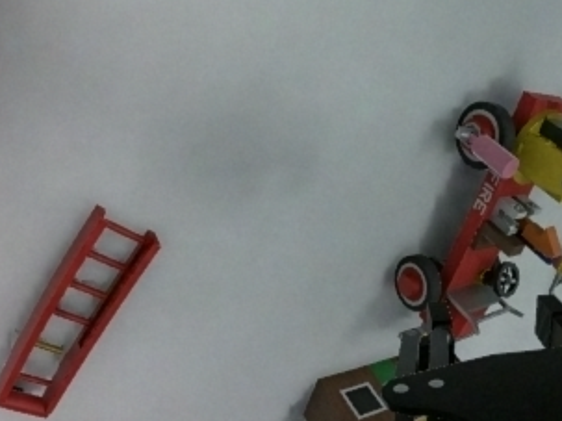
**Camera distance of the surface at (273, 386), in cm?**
Around 44.4 centimetres.

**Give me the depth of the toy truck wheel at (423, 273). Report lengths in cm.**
Around 37.1 centimetres.

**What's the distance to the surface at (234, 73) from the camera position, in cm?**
Around 24.1 centimetres.

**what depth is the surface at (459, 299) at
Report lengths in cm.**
Around 37.1 centimetres.

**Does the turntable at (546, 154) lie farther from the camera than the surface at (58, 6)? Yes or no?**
Yes.

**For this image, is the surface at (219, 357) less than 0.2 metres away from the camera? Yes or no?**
No.

